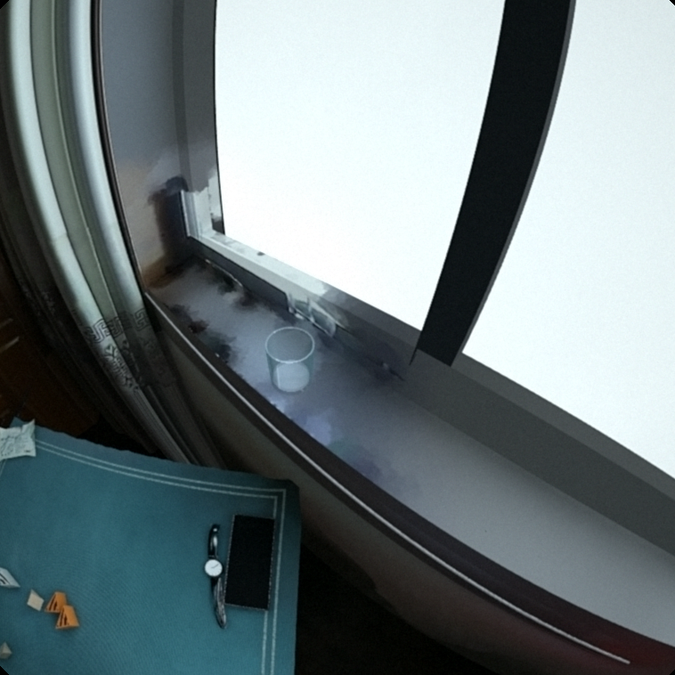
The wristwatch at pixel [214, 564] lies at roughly 0.43 m from the camera.
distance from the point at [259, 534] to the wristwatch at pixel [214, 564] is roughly 0.10 m
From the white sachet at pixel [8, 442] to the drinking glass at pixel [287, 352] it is 0.79 m.
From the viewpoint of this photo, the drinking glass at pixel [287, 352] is 0.42 m away.
